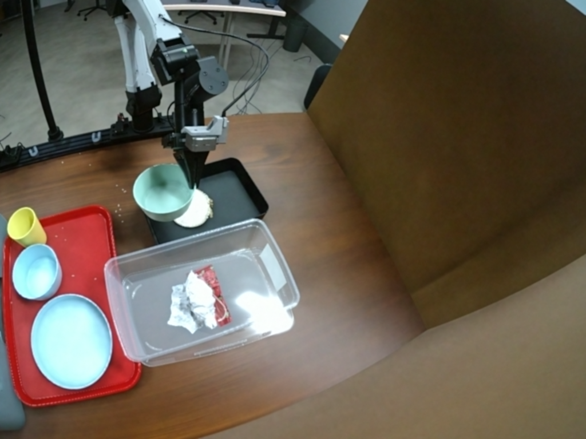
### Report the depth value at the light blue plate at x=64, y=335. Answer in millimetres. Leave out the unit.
401

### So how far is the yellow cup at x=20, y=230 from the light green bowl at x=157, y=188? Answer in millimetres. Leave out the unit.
355

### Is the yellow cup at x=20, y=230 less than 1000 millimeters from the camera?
yes

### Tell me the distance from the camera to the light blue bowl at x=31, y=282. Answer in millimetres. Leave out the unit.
423

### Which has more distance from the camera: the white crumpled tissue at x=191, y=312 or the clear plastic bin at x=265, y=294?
clear plastic bin

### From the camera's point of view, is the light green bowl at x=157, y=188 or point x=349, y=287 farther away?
point x=349, y=287

